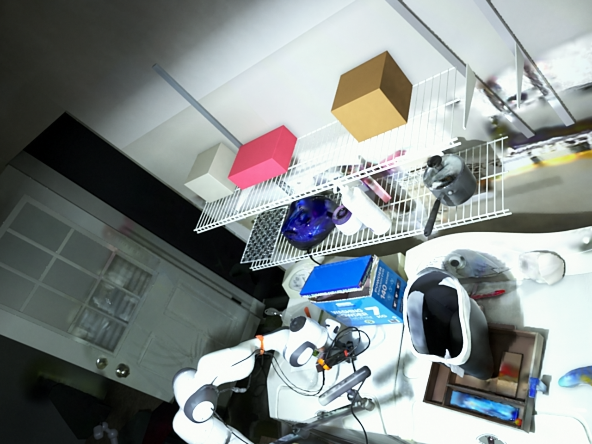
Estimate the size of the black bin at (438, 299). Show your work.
Real size ≈ 31.7 cm
Edges: (437, 267), (453, 372)
Apparent size = √((453 − 437)² + (372 − 267)²) = 106 px
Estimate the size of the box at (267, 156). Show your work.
Real size ≈ 30.6 cm
Edges: (228, 176), (296, 142)
Apparent size = √((296 − 228)² + (176 − 142)²) = 76 px
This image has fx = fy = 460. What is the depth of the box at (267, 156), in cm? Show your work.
Distance = focal length × real size / apparent size = 460 × 30.6 / 76 = 185.2 cm
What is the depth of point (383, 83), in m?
1.317
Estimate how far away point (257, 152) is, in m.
1.773
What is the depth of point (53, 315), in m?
2.592
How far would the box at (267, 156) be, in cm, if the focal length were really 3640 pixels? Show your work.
Distance = focal length × real size / apparent size = 3640 × 30.6 / 76 = 1465.6 cm
